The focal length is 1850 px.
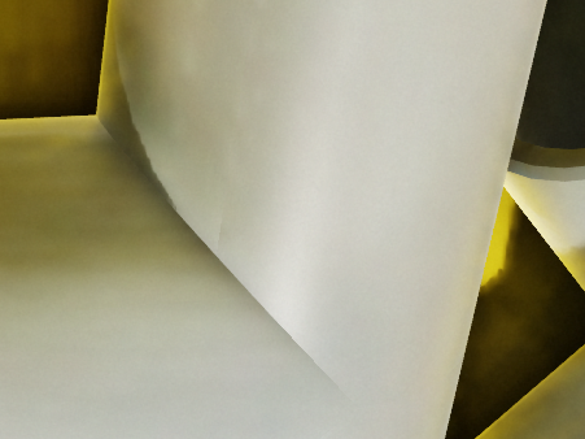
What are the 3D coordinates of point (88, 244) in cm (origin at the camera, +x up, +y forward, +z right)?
(-0.1, 8.7, -1.0)

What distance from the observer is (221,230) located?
0.292ft

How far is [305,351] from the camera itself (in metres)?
0.09

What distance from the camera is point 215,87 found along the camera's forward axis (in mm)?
86

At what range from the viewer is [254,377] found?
90 mm

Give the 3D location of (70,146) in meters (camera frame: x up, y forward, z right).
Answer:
(0.004, 0.091, -0.011)

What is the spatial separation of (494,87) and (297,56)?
1.0 centimetres

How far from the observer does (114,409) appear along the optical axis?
3.44 inches

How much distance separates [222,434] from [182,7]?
0.069ft

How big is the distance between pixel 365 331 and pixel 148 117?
0.049 feet

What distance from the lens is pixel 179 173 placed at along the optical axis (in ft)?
0.29

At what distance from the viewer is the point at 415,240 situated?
9.0cm

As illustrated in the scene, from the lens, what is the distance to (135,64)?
89mm

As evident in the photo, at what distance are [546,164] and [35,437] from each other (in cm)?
3.1
